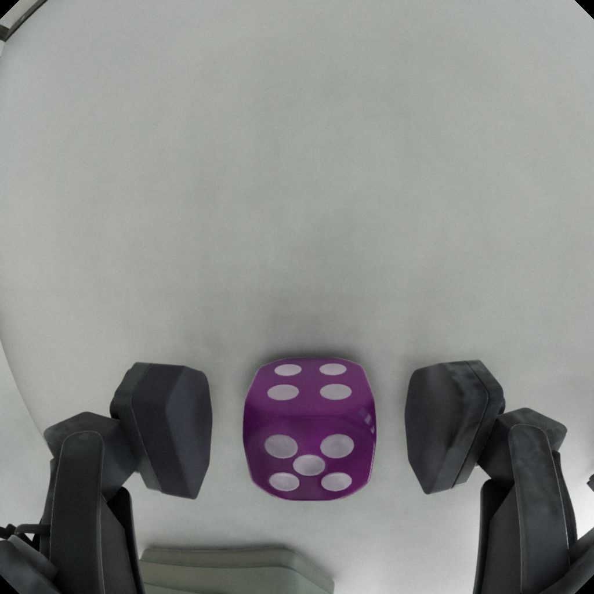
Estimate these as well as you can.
Question: i need the depth for the purple die @ 308,460
Answer: The estimated depth of the purple die @ 308,460 from the camera is 2.6 inches.

Question: From the spot at pixel 24,297, how far is the purple die @ 308,460?
Answer: Measured point to point, the spot at pixel 24,297 and the purple die @ 308,460 are 6.7 inches apart.

Question: What distance separates the spot at pixel 274,27 from the camera?
Answer: The spot at pixel 274,27 sits 3.0 inches from the camera.

